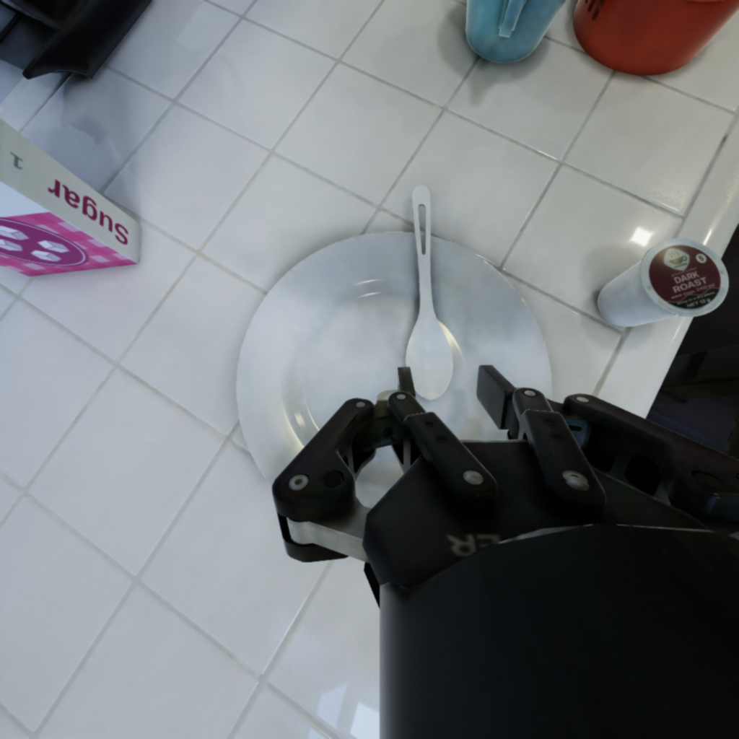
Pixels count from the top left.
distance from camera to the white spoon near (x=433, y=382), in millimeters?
196 mm

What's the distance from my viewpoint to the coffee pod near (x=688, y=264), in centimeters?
16.6 cm

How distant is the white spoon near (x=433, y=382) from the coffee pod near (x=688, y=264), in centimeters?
16.6 cm

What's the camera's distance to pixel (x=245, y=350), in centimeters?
19.2 cm

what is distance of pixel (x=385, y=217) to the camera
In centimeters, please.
23.0 cm

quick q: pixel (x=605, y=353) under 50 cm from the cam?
yes

